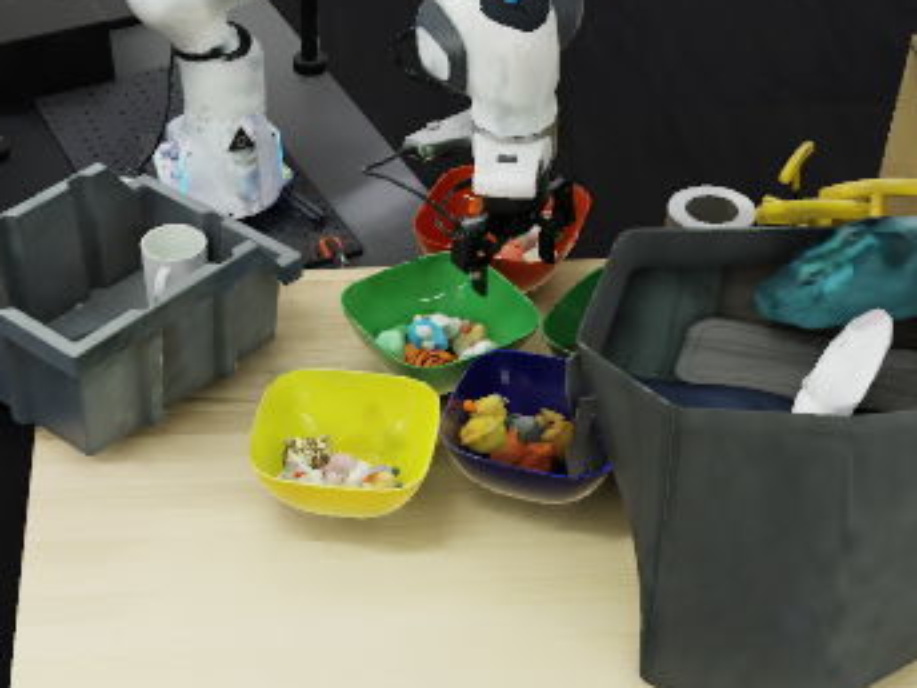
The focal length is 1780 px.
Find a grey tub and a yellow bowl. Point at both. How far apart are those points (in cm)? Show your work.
Grey tub: at (91, 214), depth ≈ 216.1 cm
Yellow bowl: at (350, 409), depth ≈ 200.0 cm
Difference in the image plane ≈ 39.7 cm
Depth difference = 216.1 − 200.0 = 16.1 cm
Total distance = √(difference in the image plane² + depth difference²) = √(39.7² + 16.1²) = 42.8 cm
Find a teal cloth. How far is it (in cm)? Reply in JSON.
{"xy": [891, 273], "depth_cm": 165.2}
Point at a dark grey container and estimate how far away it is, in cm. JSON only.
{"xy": [798, 460], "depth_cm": 158.3}
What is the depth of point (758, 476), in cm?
159.9
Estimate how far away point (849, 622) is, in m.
1.66
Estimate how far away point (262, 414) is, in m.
1.95
